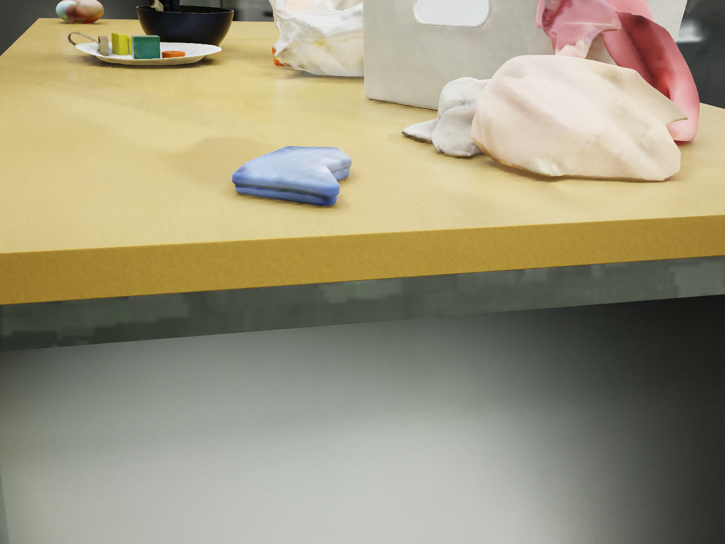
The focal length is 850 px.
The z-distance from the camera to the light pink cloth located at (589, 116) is 69.8 cm.
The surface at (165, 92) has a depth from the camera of 104.4 cm.
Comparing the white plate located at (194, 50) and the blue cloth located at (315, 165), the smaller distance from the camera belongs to the blue cloth.
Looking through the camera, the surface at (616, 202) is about 62.3 cm away.
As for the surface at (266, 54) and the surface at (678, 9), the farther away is the surface at (266, 54).
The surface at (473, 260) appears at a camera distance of 56.0 cm.
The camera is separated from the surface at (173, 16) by 143.9 cm.
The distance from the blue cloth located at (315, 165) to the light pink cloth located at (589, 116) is 23.9 cm.
